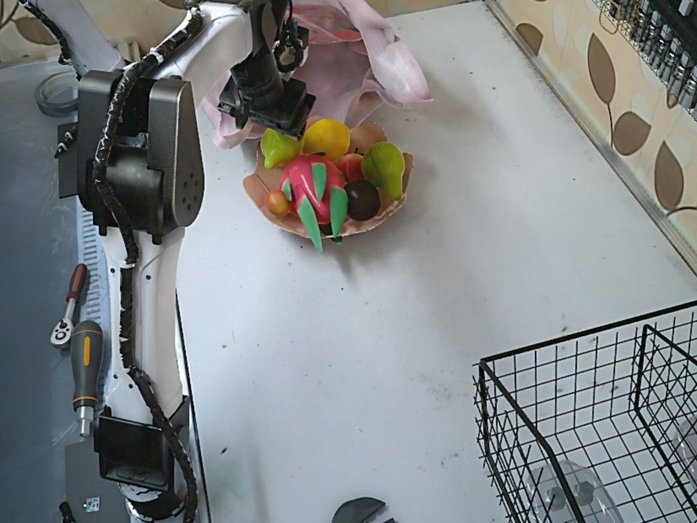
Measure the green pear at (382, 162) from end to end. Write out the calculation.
Actual size ≈ 6.9 cm
Endpoints: (380, 189), (385, 142)
Apparent size = √((385 − 380)² + (189 − 142)²) = 47 px
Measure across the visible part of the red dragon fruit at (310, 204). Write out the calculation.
Actual size ≈ 8.6 cm
Endpoints: (292, 214), (343, 188)
Apparent size = √((343 − 292)² + (214 − 188)²) = 57 px
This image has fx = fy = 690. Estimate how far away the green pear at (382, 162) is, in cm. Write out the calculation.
Depth = focal length × actual size / apparent size = 690 × 6.9 / 47 = 101.3 cm
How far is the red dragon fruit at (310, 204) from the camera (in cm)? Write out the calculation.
Depth = focal length × actual size / apparent size = 690 × 8.6 / 57 = 104.1 cm
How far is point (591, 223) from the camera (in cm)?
101.7
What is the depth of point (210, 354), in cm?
89.3
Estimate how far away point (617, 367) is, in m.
0.861
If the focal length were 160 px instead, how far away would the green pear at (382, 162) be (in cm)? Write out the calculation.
Depth = focal length × actual size / apparent size = 160 × 6.9 / 47 = 23.5 cm
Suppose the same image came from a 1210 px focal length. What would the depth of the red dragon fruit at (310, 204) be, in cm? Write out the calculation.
Depth = focal length × actual size / apparent size = 1210 × 8.6 / 57 = 182.6 cm
